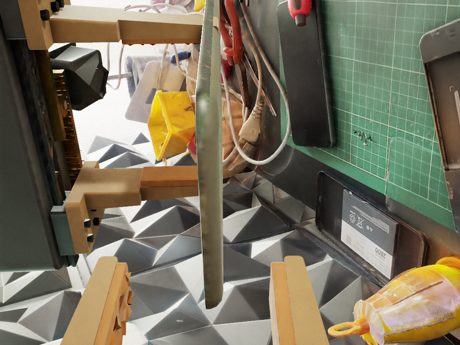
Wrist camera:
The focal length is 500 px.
Q1. How far away is the phone back cover at (213, 132) from the hand's fingertips?
[1] 3.1in [2] 1.4in
A1. [2]

Q2. Is pixel (379, 173) left or right of the robot hand?
[1] right [2] left
A2. [1]

Q3. Tell me whether the jaws would still fall short of pixel (40, 14) once pushed 2in along their axis.
[1] No [2] Yes
A3. [2]

Q4. Suppose you drive the end effector forward by 5in. Would you still come up short of pixel (379, 173)?
[1] Yes [2] No
A4. [1]

Q5. Checking alignment with pixel (40, 14): does the arm go left or right?
[1] left [2] right
A5. [1]

Q6. Can you see if pixel (442, 161) is left of the fingertips?
[1] No [2] Yes
A6. [1]

